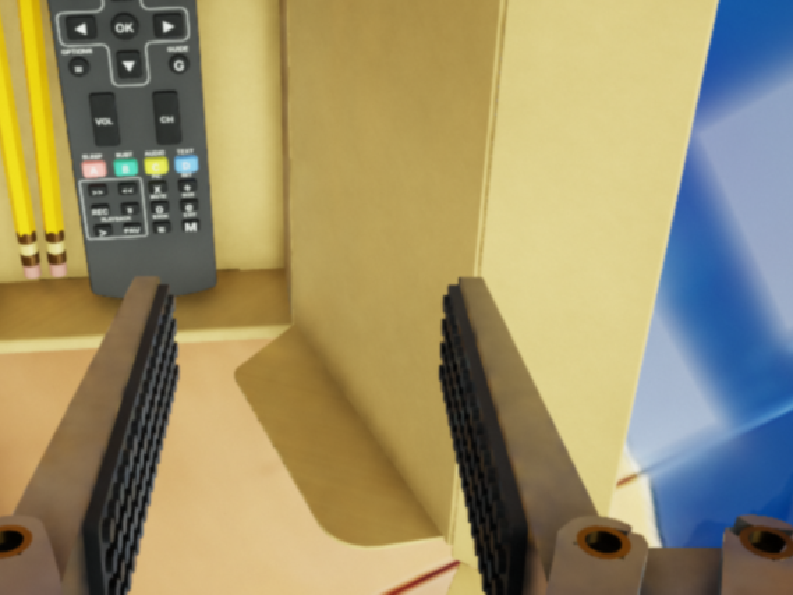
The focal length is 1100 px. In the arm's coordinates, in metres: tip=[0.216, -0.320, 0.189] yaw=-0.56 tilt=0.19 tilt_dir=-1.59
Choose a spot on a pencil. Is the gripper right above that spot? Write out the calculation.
Pencil: pixel (35, 99)
Going straight down, the gripper lands: above the image
Gap right in the image: about -0.078 m
Gap up in the image: about -0.041 m
Image right, in the arm's axes = (cos(yaw), sin(yaw)) = (cos(-0.56), sin(-0.56)) = (0.847, -0.531)
Image up, in the arm's axes = (-sin(yaw), cos(yaw)) = (0.531, 0.847)
Move = gap right * image right + gap up * image up = -0.078 * (0.847, -0.531) + (-0.041) * (0.531, 0.847) = (-0.088, 0.007) m
New position = tip + move = (0.216, -0.320) + (-0.088, 0.007) = (0.128, -0.313) m
Distance to move = sqrt((-0.088)^2 + 0.007^2) = 0.088 m
Lined up (within 0.02 m)? 0.088 >= 0.02, so no
